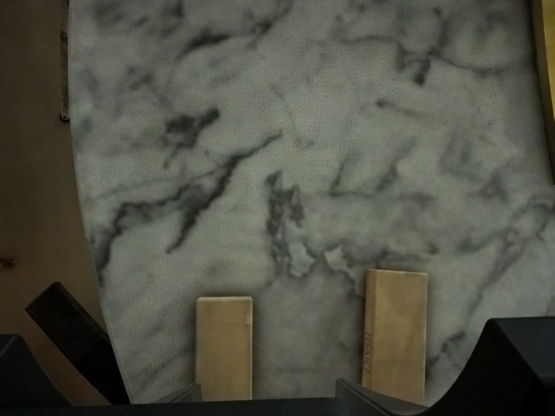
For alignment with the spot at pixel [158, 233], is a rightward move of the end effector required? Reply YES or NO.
NO

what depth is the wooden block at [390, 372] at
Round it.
19 cm

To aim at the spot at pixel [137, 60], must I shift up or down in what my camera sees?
Up

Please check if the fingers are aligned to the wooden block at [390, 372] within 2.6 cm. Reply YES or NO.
NO

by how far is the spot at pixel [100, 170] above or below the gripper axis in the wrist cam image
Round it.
5 cm up

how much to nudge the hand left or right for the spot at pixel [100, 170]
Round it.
8 cm to the left

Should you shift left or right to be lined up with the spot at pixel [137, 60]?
Left

